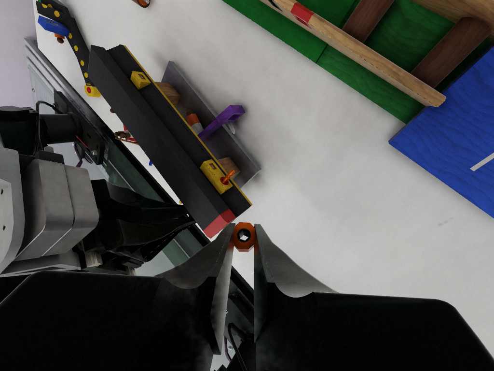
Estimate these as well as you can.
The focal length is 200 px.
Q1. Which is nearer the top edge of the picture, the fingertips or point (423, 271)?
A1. the fingertips

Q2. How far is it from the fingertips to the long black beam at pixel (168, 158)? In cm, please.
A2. 12.5 centimeters

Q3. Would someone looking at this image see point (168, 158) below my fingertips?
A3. no

